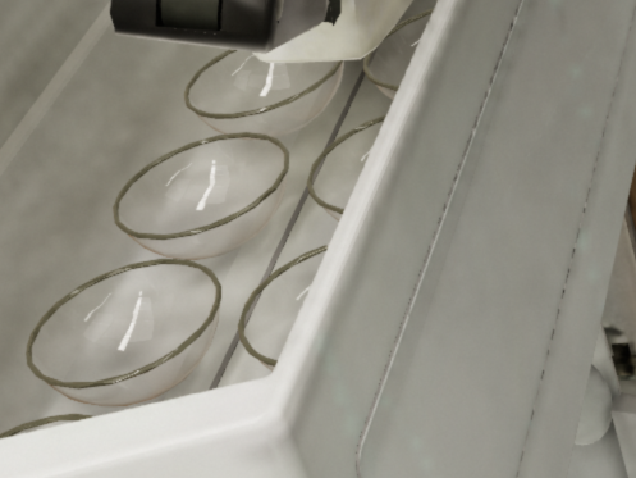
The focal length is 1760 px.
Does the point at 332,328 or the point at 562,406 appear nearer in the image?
the point at 332,328

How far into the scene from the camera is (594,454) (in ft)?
2.405

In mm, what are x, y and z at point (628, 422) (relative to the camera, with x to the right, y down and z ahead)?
(125, 73, 707)

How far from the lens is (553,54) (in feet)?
1.126

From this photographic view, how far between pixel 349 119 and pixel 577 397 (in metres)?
0.135

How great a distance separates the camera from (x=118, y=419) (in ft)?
0.699

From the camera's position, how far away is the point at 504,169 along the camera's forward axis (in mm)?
304

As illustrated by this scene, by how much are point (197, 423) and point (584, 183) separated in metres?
0.163

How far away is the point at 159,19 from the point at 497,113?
6.2 centimetres

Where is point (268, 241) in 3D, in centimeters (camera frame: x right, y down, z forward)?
(-1.2, 0.1, 40.6)

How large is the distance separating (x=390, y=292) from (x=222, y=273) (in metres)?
0.159

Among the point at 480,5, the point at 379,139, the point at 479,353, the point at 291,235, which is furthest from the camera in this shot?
the point at 291,235

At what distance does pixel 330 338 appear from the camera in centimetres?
22.4

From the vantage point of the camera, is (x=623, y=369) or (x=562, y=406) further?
(x=623, y=369)

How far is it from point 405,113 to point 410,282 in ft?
0.085

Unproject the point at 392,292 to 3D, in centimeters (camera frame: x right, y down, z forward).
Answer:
(1.0, 0.8, 24.6)

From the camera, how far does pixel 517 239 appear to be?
30.5 cm

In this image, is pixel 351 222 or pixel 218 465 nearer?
pixel 218 465

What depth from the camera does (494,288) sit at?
0.950 feet

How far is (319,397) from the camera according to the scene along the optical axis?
0.218 metres

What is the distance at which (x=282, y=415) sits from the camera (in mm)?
207

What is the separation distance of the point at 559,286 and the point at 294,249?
89 mm

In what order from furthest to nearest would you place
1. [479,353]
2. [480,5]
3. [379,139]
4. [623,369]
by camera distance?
[623,369] > [480,5] > [479,353] > [379,139]
